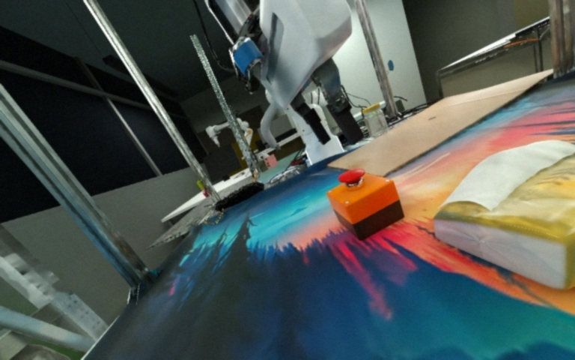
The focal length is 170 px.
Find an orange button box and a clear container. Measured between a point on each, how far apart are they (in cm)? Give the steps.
Orange button box: pixel (367, 212), depth ≈ 22.9 cm
Clear container: pixel (378, 119), depth ≈ 68.1 cm
Gap in the image plane ≈ 39.1 cm
Depth gap = 68.1 − 22.9 = 45.2 cm
Total distance = √(gap in the image plane² + depth gap²) = √(39.1² + 45.2²) = 59.8 cm
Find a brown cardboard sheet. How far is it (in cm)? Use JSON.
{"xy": [473, 109], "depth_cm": 46.5}
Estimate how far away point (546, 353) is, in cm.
9.9
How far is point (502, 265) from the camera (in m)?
0.140
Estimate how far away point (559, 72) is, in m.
0.406
